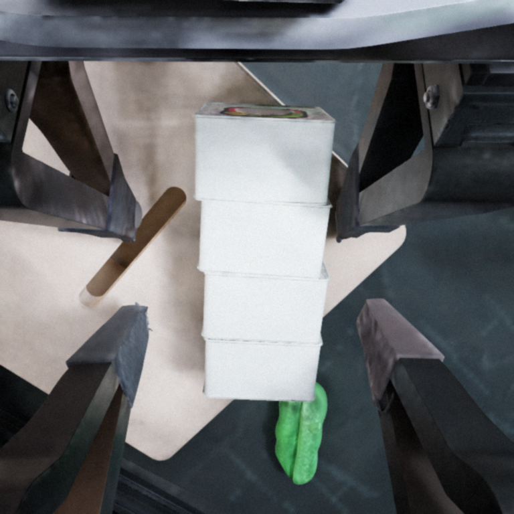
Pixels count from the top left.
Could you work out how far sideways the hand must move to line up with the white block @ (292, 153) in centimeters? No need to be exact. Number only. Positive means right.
+1
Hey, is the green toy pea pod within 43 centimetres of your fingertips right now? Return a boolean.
true
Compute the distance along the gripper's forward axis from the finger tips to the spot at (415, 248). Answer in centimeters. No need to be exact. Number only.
12
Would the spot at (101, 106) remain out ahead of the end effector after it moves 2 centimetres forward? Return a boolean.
true
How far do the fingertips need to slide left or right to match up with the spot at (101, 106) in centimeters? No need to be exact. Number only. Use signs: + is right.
-5
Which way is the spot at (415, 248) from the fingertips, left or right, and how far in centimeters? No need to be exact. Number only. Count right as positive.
+10
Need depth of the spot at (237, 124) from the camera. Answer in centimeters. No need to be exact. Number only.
12
